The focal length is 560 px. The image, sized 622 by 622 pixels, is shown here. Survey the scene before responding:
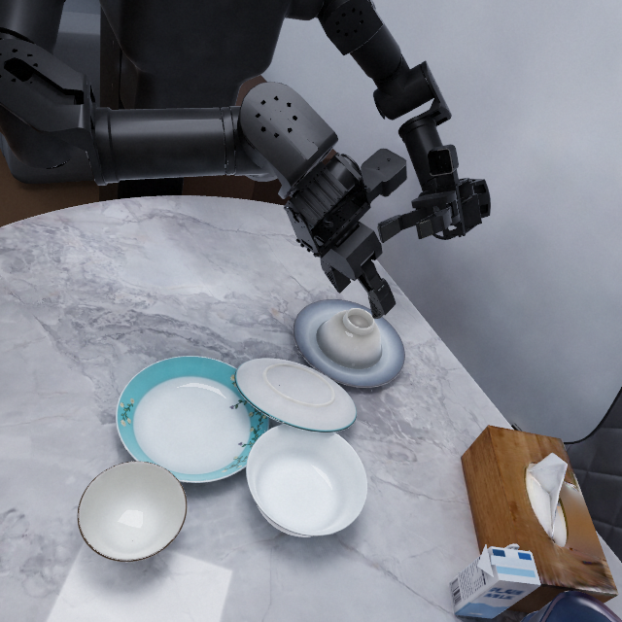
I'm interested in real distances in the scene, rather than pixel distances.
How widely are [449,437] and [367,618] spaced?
320mm

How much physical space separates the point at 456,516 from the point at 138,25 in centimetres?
84.0

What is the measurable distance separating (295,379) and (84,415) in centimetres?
29.6

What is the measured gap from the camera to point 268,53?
926 mm

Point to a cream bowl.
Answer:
[116, 500]

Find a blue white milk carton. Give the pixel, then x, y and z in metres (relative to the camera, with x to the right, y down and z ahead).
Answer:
(473,587), at (0.191, 0.325, 0.652)

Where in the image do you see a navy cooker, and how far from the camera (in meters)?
(547,608), 0.560 meters

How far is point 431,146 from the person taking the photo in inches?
46.71

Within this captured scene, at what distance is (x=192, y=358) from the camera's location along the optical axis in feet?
2.690

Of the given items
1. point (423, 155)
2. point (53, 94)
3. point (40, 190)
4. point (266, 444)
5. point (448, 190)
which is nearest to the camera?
point (53, 94)

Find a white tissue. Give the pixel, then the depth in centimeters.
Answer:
[554, 471], 73.9 centimeters

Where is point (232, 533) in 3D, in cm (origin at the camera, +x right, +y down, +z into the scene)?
(-9.6, 27.3, 68.3)

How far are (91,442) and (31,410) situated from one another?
0.092 metres

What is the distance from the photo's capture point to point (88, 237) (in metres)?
0.994

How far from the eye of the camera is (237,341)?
2.988ft

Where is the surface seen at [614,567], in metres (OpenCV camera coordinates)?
(0.434, 0.366, 0.794)

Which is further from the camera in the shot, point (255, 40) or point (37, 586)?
point (255, 40)

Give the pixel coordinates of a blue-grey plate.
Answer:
(327,308)

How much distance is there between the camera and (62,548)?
62.0 centimetres

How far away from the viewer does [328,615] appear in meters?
0.645

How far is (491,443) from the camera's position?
78.3 cm

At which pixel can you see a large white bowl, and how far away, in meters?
[294,493], 0.733 meters

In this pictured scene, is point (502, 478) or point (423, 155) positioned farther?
point (423, 155)
